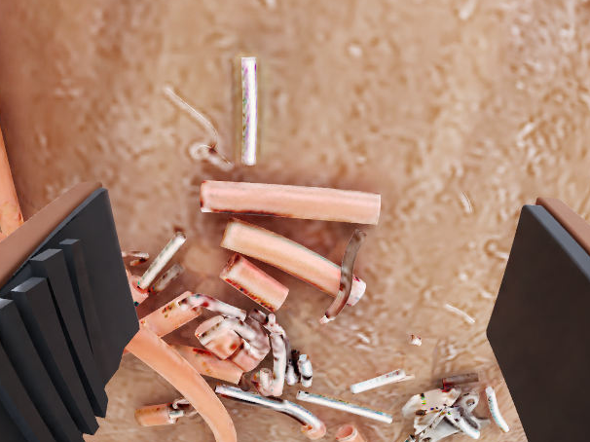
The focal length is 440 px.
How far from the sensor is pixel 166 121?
10.2cm

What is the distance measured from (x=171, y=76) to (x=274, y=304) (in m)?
0.06

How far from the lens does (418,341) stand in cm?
12.4

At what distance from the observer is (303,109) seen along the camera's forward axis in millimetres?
99

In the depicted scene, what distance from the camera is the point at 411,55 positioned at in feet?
0.30

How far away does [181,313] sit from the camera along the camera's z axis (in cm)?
11.6

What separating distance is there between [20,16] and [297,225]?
9.4 cm

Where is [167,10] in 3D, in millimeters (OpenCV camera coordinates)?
(-29, -49, 90)

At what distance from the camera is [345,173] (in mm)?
106

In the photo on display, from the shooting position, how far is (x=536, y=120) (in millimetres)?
96

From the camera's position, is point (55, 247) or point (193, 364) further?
point (193, 364)

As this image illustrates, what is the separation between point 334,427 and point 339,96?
11.9 centimetres

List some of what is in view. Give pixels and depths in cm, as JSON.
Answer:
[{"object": "long white offcut", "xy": [367, 414], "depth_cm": 14.1}, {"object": "stubby orange sheath", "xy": [254, 280], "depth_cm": 11.3}]

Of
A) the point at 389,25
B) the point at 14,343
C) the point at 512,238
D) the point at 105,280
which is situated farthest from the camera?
the point at 512,238

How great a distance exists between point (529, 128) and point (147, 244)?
0.11m

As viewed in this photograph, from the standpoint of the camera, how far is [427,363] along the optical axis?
5.24 inches

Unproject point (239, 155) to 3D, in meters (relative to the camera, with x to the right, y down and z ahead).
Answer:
(-0.014, -0.016, 0.105)

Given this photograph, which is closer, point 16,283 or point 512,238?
point 16,283
